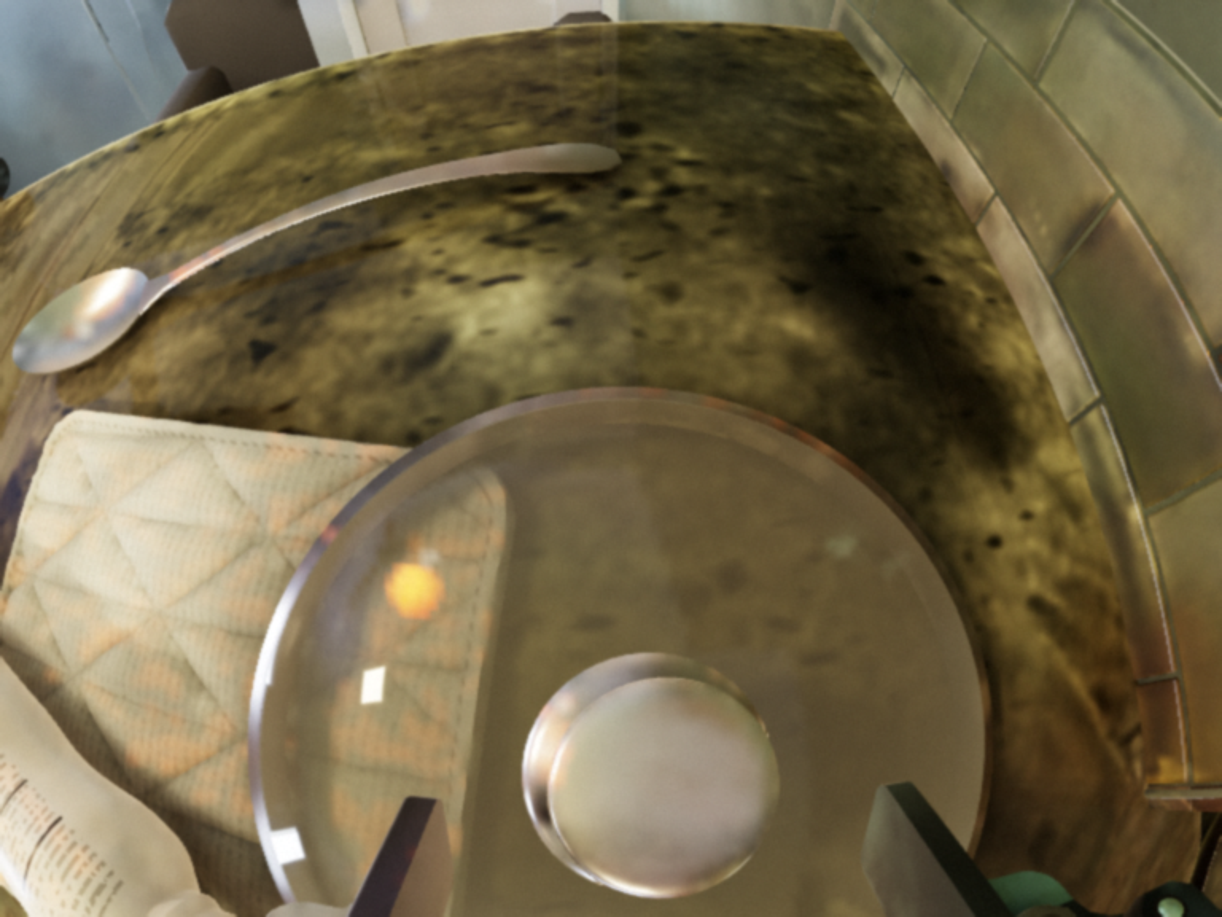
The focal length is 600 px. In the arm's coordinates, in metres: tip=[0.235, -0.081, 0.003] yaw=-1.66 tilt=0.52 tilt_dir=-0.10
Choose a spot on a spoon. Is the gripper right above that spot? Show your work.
Spoon: at (77, 339)
Where the gripper would land: (660, 807)
Offset right in the picture: about -0.249 m
Offset up in the picture: about 0.147 m
Picture right, in the arm's axes = (cos(yaw), sin(yaw)) = (cos(-1.66), sin(-1.66)) = (-0.089, -0.996)
Picture up, in the arm's axes = (-sin(yaw), cos(yaw)) = (0.996, -0.089)
Move = offset right * picture right + offset up * picture up = -0.249 * (-0.089, -0.996) + 0.147 * (0.996, -0.089) = (0.169, 0.235) m
Goal = tip + move = (0.235, -0.081) + (0.169, 0.235) = (0.404, 0.154) m
Distance to move = sqrt(0.169^2 + 0.235^2) = 0.289 m
Lined up (within 0.02 m)? 0.289 >= 0.02, so no
